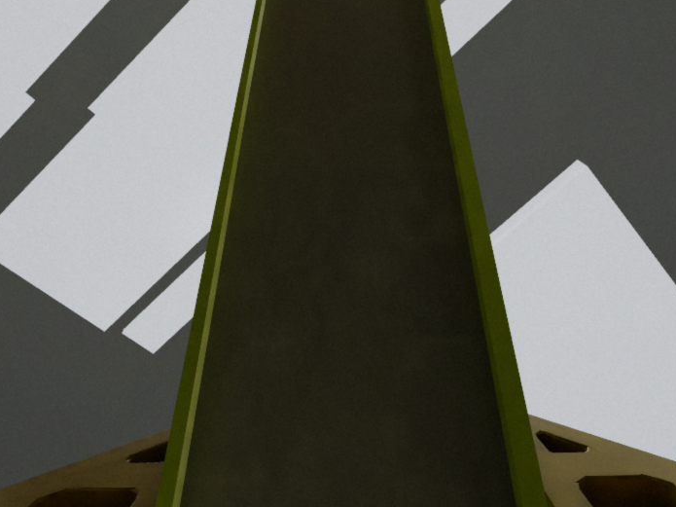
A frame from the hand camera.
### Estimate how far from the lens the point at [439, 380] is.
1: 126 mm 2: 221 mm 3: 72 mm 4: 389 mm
3

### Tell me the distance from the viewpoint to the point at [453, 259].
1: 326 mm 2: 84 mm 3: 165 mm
2

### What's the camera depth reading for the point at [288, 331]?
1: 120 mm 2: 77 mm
2

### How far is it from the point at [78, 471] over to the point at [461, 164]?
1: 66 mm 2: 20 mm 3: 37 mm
1

